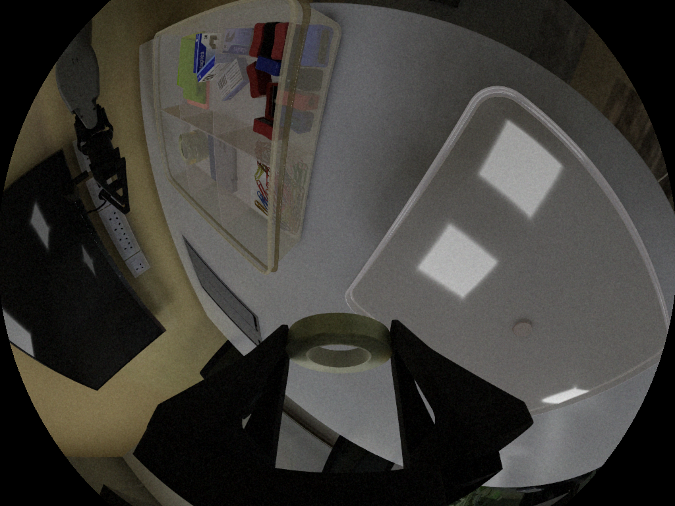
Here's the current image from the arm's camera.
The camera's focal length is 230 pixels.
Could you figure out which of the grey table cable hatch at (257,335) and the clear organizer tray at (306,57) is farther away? The grey table cable hatch
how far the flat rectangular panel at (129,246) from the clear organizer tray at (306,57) 946 mm
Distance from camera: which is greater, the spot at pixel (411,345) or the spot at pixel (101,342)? The spot at pixel (101,342)
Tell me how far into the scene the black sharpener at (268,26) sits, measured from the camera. 118 mm
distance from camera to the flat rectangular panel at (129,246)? 644 mm
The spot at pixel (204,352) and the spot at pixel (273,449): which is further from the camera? The spot at pixel (204,352)
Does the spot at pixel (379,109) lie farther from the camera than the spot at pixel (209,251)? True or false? False
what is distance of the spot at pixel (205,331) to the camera 1444 mm
